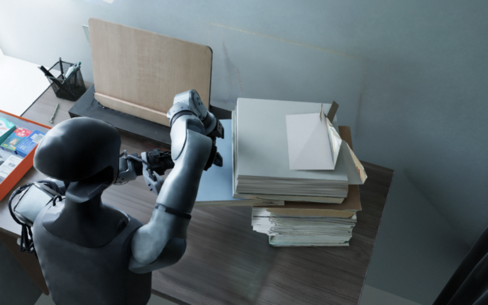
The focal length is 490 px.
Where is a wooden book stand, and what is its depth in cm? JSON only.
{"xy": [137, 86], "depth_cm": 138.7}
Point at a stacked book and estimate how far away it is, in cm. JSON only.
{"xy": [259, 197], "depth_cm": 110.7}
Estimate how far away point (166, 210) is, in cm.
84.4
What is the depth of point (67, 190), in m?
0.856
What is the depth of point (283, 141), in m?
1.146
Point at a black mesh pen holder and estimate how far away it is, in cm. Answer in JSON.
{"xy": [68, 88], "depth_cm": 155.2}
